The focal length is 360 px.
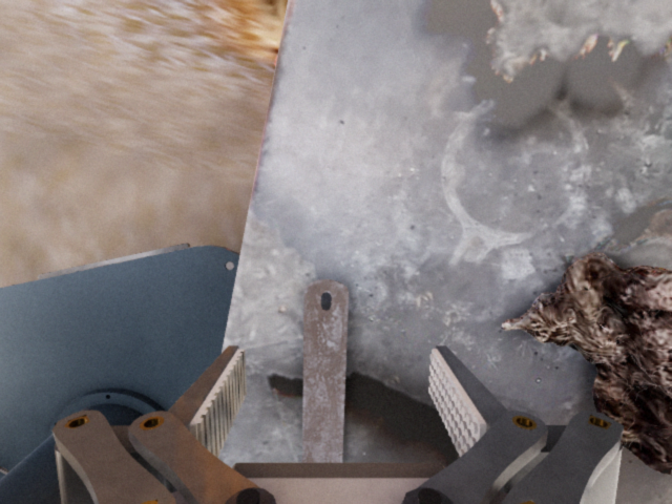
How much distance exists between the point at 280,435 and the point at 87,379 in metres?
0.438

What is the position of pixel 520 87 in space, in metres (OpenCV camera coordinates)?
(0.096, -0.086, 0.187)

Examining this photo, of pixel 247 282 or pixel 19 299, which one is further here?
pixel 19 299

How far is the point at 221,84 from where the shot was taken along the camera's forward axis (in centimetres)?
68.0

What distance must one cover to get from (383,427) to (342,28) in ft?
0.737

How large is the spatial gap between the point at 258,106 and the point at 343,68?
1.829 ft

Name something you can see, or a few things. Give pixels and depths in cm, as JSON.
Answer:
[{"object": "flat metal bar", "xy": [319, 351], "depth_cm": 20.4}]

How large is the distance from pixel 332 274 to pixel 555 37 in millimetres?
169

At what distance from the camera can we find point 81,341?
0.500 metres

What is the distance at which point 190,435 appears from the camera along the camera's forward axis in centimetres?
9.2

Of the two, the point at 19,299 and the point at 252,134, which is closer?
the point at 19,299

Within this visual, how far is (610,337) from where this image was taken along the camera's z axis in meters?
0.181

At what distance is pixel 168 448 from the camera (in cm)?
8.7

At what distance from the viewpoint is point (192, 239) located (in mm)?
729

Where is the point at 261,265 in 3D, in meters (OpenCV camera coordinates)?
(-0.041, 0.007, 0.201)

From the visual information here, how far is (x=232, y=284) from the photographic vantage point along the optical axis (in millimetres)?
488

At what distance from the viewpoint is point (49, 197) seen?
2.334ft

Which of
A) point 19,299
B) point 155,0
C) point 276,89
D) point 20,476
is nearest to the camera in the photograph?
point 276,89
